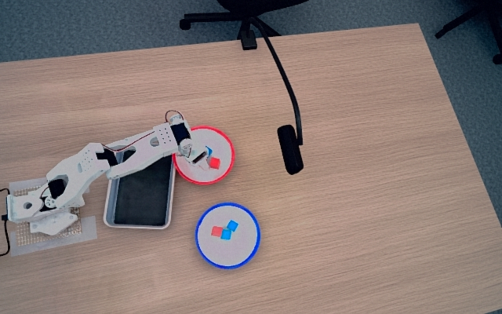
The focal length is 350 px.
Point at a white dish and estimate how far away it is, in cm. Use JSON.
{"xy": [220, 257], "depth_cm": 76.7}
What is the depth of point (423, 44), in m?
1.053
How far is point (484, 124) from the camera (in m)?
1.902
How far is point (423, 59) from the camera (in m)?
1.035
